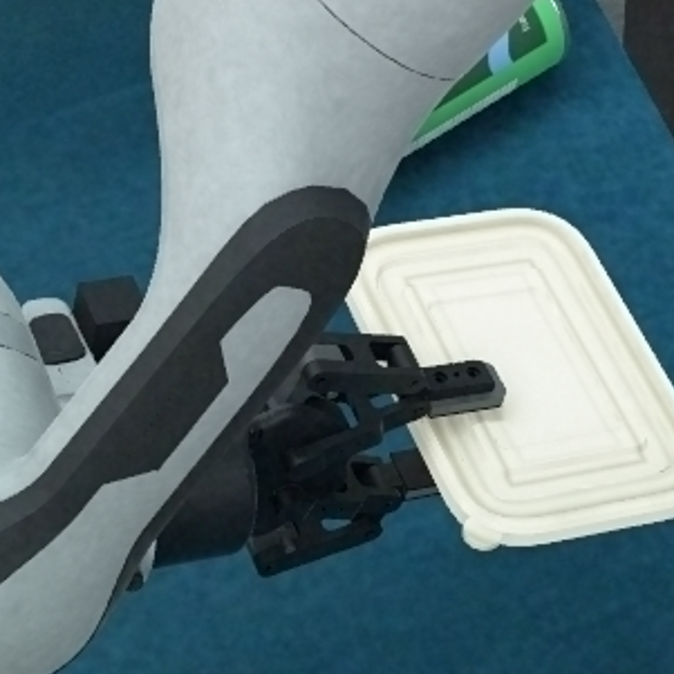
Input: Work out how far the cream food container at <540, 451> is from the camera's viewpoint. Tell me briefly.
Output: 1.51 meters.
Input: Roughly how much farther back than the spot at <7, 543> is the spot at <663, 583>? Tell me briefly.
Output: Looks like 0.41 meters.
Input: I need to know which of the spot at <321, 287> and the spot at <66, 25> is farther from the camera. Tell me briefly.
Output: I think the spot at <66, 25>.
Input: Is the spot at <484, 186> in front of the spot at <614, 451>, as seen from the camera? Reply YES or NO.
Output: NO
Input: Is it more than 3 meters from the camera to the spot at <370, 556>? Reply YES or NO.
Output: NO
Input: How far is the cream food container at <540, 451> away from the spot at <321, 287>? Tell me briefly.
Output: Close to 0.28 meters.
